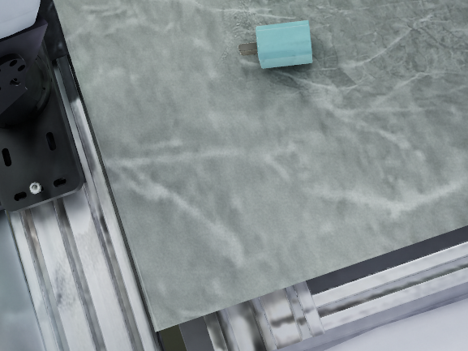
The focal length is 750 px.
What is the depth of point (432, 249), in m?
0.653
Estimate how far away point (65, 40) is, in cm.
65.7
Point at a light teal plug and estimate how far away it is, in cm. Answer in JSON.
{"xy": [284, 40], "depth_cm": 58.1}
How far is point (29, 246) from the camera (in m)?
0.632
